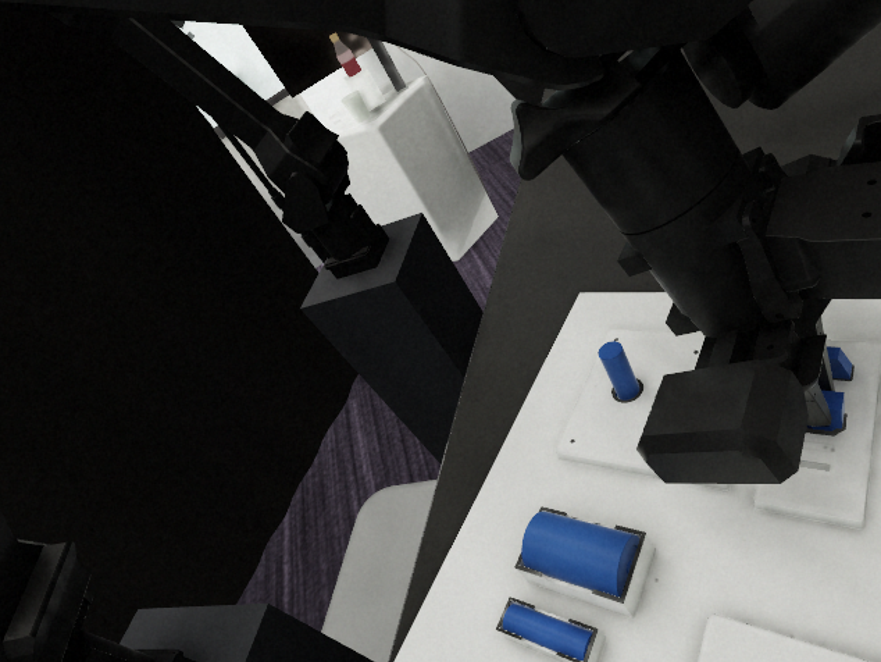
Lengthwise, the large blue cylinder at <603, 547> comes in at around 2.4 inches.
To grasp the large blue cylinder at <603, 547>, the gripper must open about 1.3 inches.
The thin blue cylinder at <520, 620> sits 11.9 inches from the camera.
